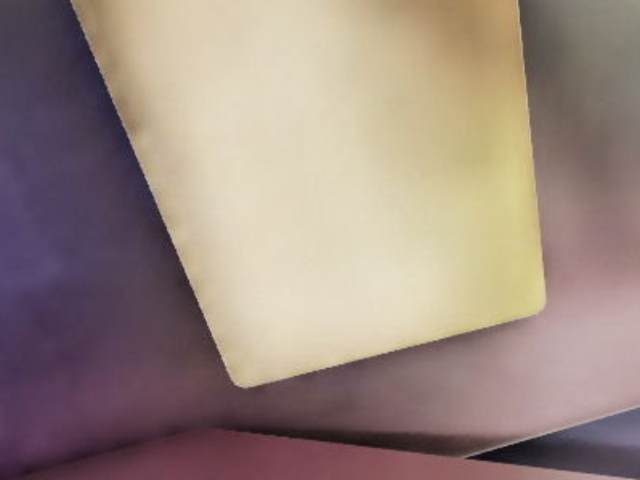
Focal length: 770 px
Q: what is distance of pixel column 236, row 276 to the camera
A rough figure will do.
A: 0.08 m
Q: Which object has the greater depth, pixel column 180, row 198 or pixel column 528, row 79?
A: pixel column 528, row 79
Q: Which one is closer to the lens, pixel column 591, row 238 or pixel column 53, row 18, in this image?
A: pixel column 53, row 18
Q: More than 0.04 m between the camera and pixel column 39, row 138?
A: yes
Q: Estimate depth: pixel column 363, row 331. A rough figure will do.
A: 0.09 m
Q: Tell me how far it is between pixel column 39, row 138 and pixel column 236, row 276. A rough figure will do.
A: 0.03 m
Q: Can you estimate how far pixel column 53, row 18 is from pixel column 363, row 331? A rough figure will do.
A: 0.05 m
